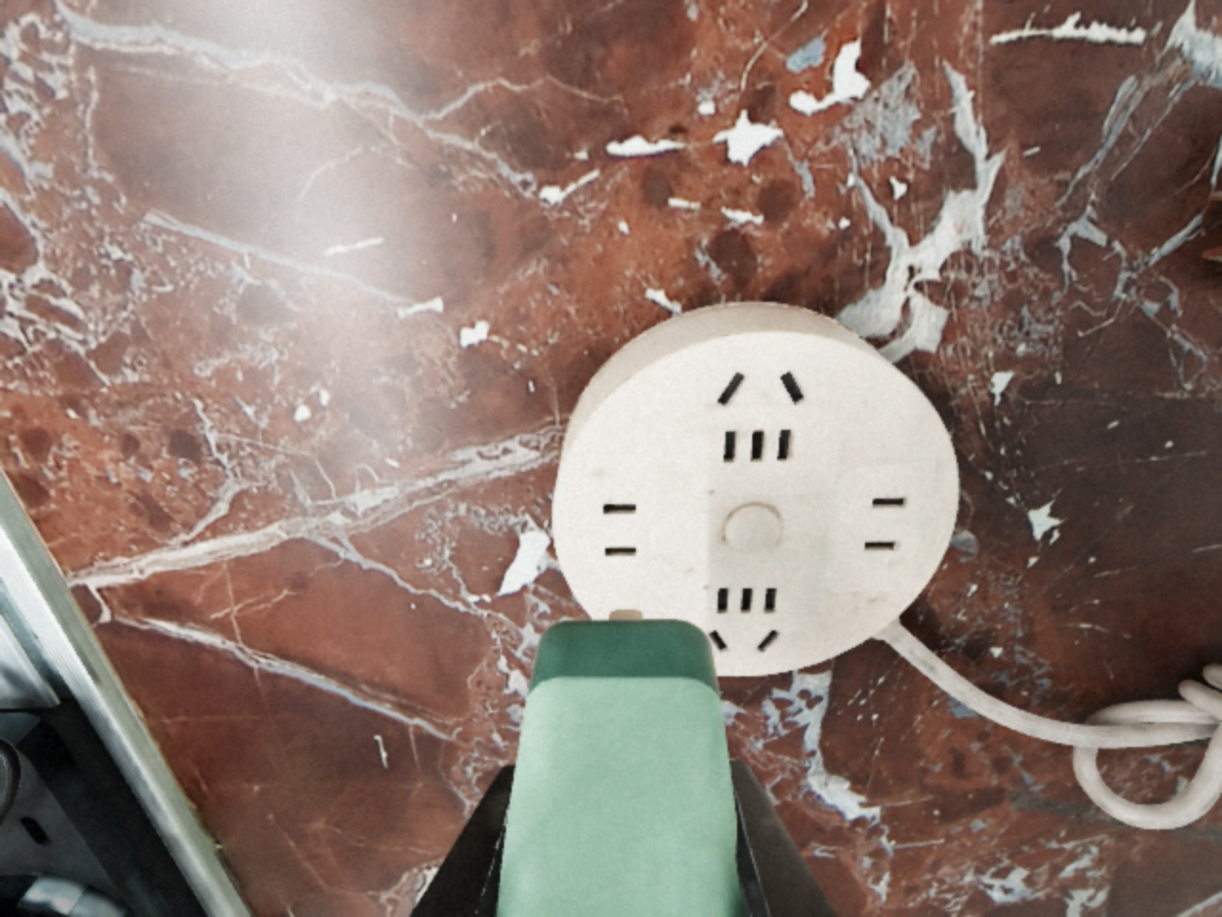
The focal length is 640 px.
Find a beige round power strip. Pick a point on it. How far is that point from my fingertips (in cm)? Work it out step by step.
Where the fingertips would meet: pixel (624, 794), depth ≈ 9.3 cm
Beige round power strip: pixel (829, 537), depth ≈ 16.0 cm
Ahead = object depth - fingertip depth = 16.0 - 9.3 = 6.7 cm
Right of the fingertips ≈ 5.3 cm
Down from the fingertips ≈ -2.9 cm
Total distance = √(ahead² + right² + down²) = √(6.7² + 5.3² + (-2.9)²) = 9.0 cm
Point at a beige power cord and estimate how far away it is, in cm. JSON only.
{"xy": [1163, 715], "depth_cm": 21.0}
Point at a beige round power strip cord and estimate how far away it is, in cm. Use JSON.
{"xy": [936, 667], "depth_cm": 19.6}
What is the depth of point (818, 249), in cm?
15.7
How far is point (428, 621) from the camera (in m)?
0.212
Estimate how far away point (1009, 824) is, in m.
0.255
